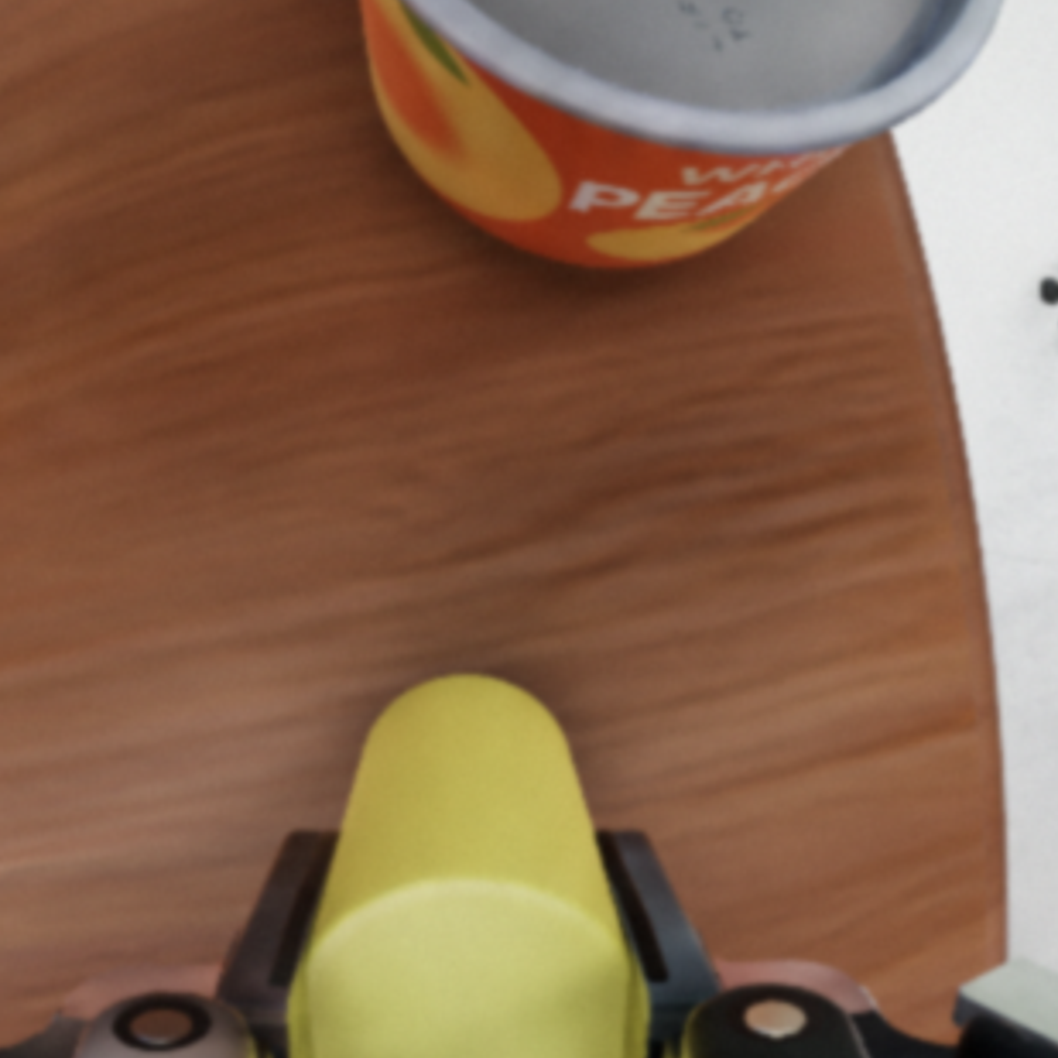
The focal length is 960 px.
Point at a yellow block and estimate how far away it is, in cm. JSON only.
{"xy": [419, 967], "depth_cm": 7.3}
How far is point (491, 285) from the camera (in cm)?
12.8
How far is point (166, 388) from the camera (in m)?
0.127
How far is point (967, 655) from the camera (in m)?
0.136
